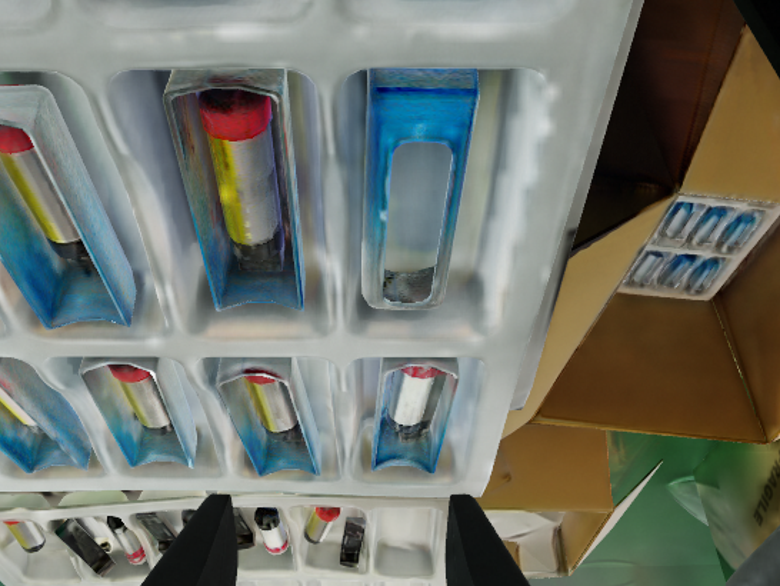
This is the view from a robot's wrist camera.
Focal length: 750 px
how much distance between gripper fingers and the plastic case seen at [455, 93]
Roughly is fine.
10 centimetres
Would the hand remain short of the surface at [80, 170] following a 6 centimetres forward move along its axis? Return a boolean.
true
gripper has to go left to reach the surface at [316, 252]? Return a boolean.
true
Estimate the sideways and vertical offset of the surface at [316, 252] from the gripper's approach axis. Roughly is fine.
left: 1 centimetre; down: 3 centimetres
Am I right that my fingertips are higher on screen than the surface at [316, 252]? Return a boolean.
false
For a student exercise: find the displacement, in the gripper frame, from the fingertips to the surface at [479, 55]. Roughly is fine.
right: 3 centimetres; up: 4 centimetres; forward: 8 centimetres
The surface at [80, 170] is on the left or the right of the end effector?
left
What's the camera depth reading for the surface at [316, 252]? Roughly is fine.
23 centimetres
